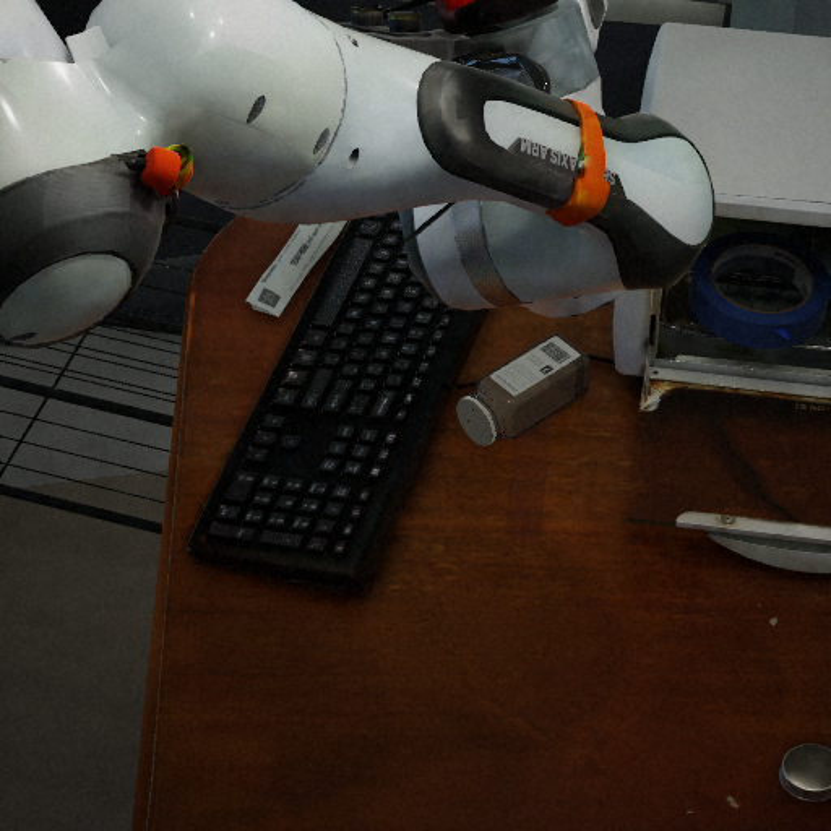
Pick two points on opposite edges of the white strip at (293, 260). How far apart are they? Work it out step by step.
Real size ≈ 2.8 cm
Edges: (281, 251), (308, 271)
Size in pixels = √((308 - 281)² + (271 - 251)²) = 34 px
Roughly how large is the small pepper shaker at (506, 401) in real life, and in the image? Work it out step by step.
Real size ≈ 11.1 cm
Edges: (464, 428), (584, 353)
Size in pixels = √((584 - 464)² + (428 - 353)²) = 142 px
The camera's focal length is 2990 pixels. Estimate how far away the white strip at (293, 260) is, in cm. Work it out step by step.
Depth = focal length · real size / size in pixels = 2990 · 2.8 / 34 = 246.2 cm
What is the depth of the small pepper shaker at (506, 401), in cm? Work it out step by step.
Depth = focal length · real size / size in pixels = 2990 · 11.1 / 142 = 233.7 cm
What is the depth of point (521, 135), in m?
1.567
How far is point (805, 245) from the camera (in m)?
2.451
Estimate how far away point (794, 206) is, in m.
2.210
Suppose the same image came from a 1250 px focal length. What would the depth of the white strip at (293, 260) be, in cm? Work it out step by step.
Depth = focal length · real size / size in pixels = 1250 · 2.8 / 34 = 102.9 cm
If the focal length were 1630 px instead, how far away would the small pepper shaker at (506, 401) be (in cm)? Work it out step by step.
Depth = focal length · real size / size in pixels = 1630 · 11.1 / 142 = 127.4 cm
